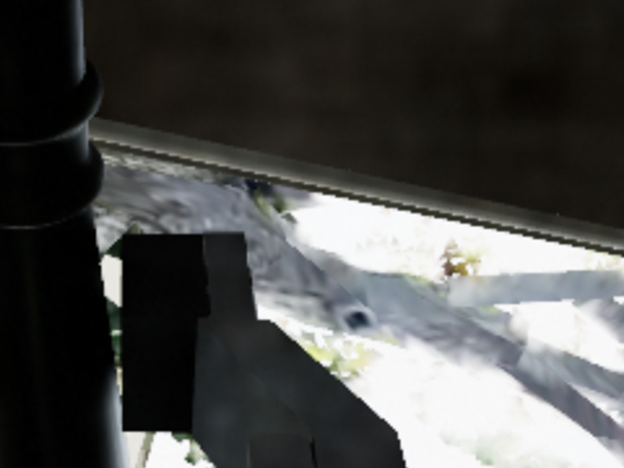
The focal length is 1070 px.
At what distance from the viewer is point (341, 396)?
0.338ft

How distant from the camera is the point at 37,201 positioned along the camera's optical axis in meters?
0.10

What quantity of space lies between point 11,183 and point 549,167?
109 mm

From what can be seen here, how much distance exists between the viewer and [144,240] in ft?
0.40

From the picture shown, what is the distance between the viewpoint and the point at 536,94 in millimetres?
177

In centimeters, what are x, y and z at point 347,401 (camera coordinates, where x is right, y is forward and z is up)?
(0.3, 10.2, -1.6)

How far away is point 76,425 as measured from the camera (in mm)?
120

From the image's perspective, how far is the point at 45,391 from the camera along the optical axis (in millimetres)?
116

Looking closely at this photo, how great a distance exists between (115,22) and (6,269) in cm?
6.4

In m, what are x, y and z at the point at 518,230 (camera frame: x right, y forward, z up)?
(0.036, 0.202, 0.001)

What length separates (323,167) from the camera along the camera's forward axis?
18.3 centimetres

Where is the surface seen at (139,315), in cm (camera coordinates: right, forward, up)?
(-1.8, 11.0, -0.9)

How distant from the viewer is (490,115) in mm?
178

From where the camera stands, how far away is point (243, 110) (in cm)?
17.2
